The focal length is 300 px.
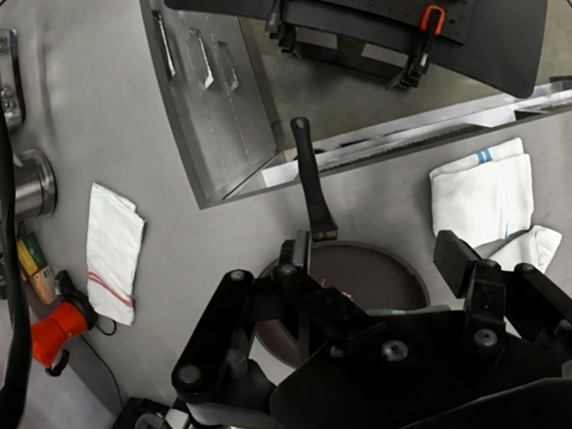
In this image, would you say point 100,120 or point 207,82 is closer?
point 100,120

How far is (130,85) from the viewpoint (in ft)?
1.514

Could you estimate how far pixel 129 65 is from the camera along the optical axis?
1.472 feet

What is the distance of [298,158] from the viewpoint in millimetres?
367

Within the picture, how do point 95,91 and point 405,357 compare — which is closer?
point 405,357

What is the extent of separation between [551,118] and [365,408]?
55.9cm

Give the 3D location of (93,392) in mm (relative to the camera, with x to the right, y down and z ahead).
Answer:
(-627, 590, 728)

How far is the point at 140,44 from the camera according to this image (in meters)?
0.432

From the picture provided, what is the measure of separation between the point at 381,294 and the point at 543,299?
1.474 feet

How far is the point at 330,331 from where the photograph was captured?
0.262 feet

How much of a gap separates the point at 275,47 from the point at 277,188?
1019mm

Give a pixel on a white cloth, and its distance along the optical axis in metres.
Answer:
(119, 262), 0.591 metres

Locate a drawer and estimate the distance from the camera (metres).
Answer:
(224, 122), 0.784 metres

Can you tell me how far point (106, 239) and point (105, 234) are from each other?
12 millimetres

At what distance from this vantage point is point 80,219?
23.36 inches

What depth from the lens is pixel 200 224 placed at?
0.530 m

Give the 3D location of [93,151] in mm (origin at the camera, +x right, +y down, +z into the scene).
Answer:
(-400, -115, 524)

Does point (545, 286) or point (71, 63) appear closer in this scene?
point (545, 286)

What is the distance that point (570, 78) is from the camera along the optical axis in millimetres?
833
